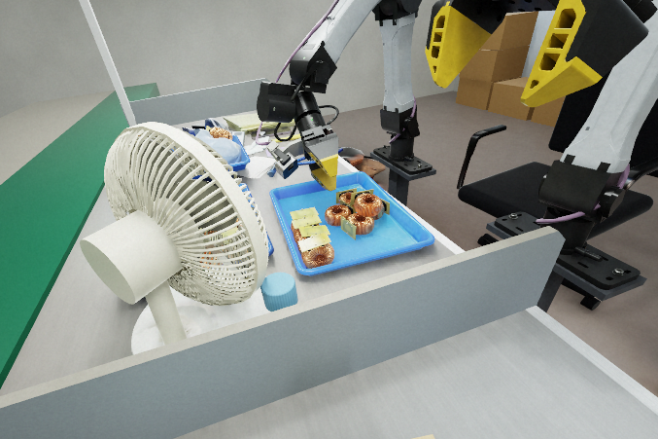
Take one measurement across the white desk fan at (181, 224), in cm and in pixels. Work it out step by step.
Physical span ≈ 18.1 cm
Edge pixels: (83, 255), (253, 203)
Span in pixels = √((253 - 83)² + (255 - 203)²) = 178 px
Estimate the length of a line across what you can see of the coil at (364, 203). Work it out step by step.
Physical span ≈ 5.5 cm
Edge pixels: (353, 206), (381, 200)
Span in pixels = √((381 - 353)² + (206 - 200)²) = 29 px
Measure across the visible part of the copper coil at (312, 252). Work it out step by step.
Physical span ≈ 5.4 cm
Edge pixels: (301, 257), (331, 246)
Span in pixels = √((331 - 301)² + (257 - 246)²) = 32 px
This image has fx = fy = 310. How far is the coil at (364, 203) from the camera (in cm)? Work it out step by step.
Distance = focal length × physical span / span in pixels = 310 × 5.5 / 29 = 58.8 cm
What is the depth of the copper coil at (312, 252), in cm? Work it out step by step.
Distance = focal length × physical span / span in pixels = 310 × 5.4 / 32 = 52.3 cm
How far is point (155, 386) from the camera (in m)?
0.289
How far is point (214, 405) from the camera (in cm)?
33.1
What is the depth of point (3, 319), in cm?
50.9
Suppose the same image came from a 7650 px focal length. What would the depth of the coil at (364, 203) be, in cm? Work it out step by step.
Distance = focal length × physical span / span in pixels = 7650 × 5.5 / 29 = 1450.9 cm
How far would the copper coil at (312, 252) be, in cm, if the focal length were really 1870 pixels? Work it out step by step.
Distance = focal length × physical span / span in pixels = 1870 × 5.4 / 32 = 315.6 cm
